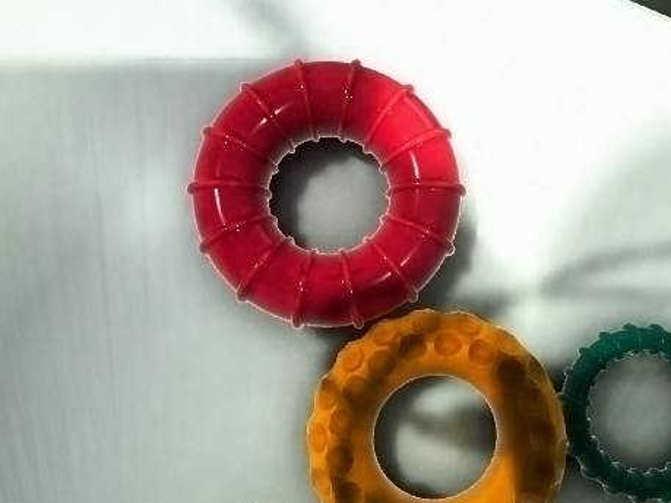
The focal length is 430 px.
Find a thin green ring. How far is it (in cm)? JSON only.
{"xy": [586, 445], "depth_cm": 15.2}
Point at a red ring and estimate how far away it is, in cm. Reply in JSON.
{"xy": [420, 136], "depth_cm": 14.2}
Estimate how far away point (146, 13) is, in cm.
17.0
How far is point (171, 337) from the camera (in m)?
0.161
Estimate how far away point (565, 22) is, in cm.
17.5
